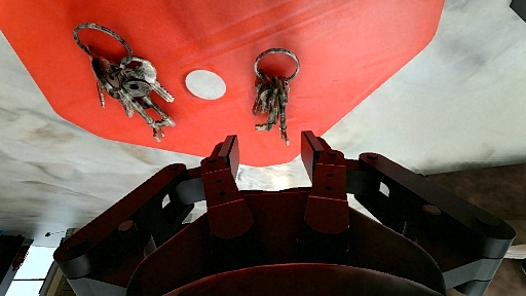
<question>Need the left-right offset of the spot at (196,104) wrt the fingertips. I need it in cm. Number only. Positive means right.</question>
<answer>-6.8</answer>
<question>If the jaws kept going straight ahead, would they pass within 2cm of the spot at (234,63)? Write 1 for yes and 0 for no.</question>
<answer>0</answer>
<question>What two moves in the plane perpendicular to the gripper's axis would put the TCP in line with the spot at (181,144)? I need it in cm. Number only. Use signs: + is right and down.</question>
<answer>-10.7, 4.3</answer>
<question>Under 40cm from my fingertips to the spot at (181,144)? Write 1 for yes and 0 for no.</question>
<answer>1</answer>
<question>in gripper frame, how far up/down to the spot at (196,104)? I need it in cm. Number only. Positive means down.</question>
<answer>-1.7</answer>
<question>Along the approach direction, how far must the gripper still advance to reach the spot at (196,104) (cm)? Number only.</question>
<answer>6.5</answer>
